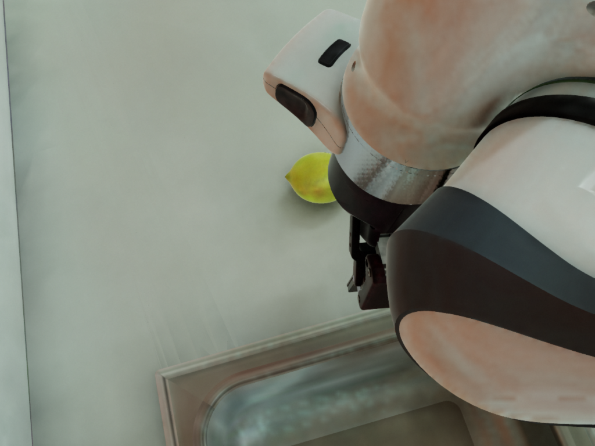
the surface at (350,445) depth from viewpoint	65.9 cm.
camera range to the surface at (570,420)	21.3 cm.
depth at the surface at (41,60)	79.6 cm.
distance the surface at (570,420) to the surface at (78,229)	57.4 cm.
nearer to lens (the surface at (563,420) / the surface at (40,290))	The surface at (563,420).
